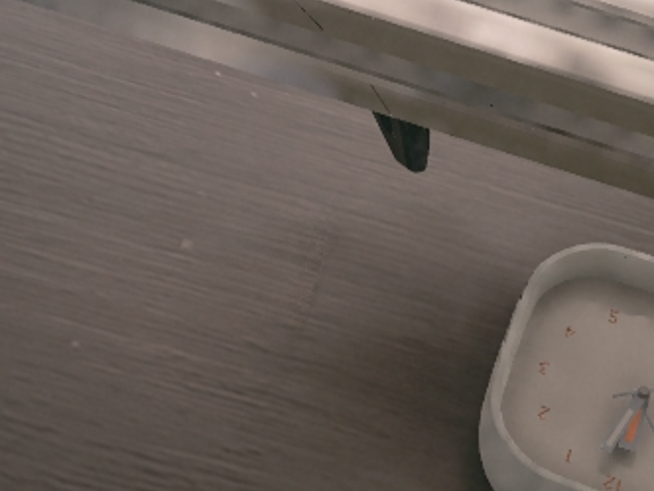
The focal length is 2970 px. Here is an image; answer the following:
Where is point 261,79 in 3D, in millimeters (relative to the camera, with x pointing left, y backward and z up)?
(23, -1055, 59)

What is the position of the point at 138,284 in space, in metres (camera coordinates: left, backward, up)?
(0.063, -1.002, -0.013)

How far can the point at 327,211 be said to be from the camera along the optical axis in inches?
40.49

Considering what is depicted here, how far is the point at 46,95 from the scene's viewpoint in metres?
1.039

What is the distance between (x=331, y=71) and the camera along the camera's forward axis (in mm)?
579

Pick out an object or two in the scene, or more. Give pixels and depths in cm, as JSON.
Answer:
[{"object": "white square clock", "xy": [593, 411], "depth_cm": 95.3}]

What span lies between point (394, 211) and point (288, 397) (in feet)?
0.278

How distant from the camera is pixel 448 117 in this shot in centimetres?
58.1

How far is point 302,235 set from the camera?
3.352 ft

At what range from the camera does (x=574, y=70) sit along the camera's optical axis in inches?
22.15

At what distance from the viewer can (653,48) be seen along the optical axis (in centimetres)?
57.8

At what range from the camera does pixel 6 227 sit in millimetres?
1008

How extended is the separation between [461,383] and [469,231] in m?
0.061

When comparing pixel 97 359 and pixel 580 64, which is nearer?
pixel 580 64

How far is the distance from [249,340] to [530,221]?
11.3cm

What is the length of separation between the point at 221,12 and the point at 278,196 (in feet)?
1.465
